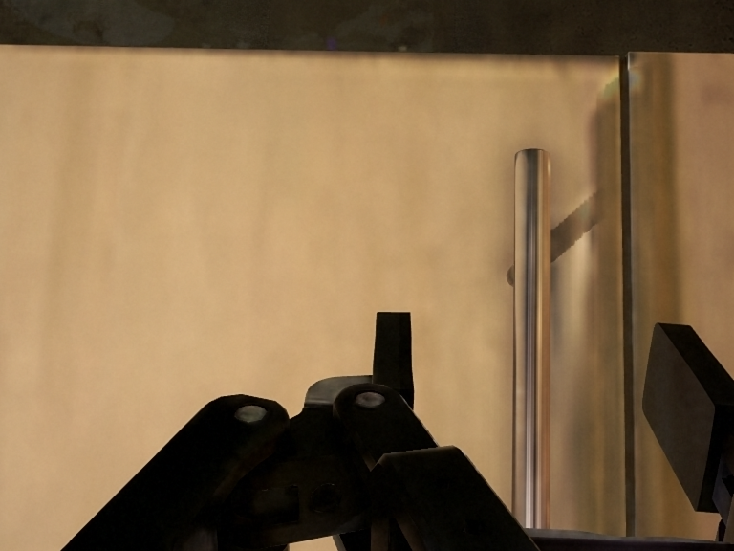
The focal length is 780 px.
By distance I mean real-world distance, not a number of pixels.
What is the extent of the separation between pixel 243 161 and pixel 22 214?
0.087 meters

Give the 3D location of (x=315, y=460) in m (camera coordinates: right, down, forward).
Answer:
(-0.008, 0.028, 0.119)

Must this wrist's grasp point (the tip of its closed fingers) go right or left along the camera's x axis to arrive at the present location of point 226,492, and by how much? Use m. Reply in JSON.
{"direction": "left", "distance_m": 0.054}

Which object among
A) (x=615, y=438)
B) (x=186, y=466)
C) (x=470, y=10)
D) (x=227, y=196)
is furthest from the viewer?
(x=470, y=10)

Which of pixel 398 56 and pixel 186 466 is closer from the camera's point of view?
pixel 186 466

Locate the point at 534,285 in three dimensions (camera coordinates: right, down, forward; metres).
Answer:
(0.054, 0.003, 0.251)

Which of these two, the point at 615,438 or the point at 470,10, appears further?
the point at 470,10

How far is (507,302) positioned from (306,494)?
179 millimetres

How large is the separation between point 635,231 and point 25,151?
235mm

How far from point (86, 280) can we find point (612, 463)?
20.4 centimetres

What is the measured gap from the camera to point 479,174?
11.64 inches

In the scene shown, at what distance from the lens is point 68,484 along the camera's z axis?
28.4 centimetres

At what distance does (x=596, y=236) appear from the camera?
0.290m

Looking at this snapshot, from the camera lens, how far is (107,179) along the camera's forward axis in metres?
0.302

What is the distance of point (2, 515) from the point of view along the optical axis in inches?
11.14

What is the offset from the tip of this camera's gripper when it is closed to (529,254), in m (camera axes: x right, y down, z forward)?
(0.018, -0.024, 0.079)

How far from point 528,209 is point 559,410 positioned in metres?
0.076

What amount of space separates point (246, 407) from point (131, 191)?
0.200 m

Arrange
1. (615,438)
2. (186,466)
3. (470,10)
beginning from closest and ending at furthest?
(186,466) < (615,438) < (470,10)

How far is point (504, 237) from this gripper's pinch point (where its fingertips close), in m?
0.123

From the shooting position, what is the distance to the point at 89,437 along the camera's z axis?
286 mm

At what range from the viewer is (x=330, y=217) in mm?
296

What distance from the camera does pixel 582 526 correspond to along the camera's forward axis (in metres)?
0.274

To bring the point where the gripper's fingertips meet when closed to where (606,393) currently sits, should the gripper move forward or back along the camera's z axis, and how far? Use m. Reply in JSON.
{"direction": "forward", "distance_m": 0.107}

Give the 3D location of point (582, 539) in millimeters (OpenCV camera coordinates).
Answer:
(27, 33, 99)

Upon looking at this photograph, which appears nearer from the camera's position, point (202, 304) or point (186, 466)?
point (186, 466)

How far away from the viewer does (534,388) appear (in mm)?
246
